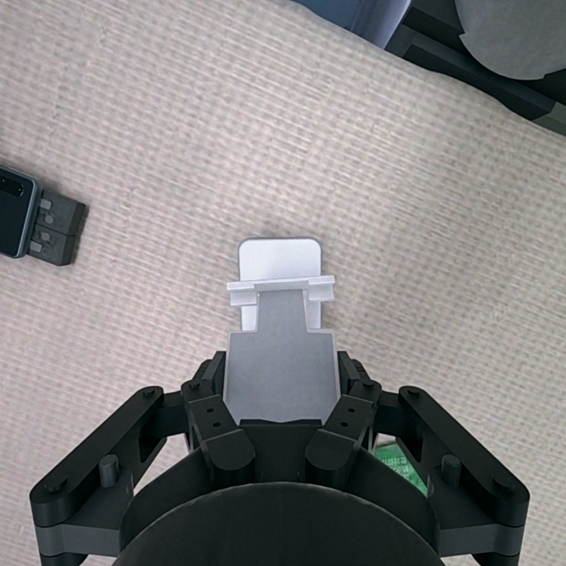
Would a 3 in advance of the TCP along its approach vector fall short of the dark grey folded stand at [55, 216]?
yes

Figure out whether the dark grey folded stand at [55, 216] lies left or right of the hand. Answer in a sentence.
Relative to the gripper, the dark grey folded stand at [55, 216] is on the left.

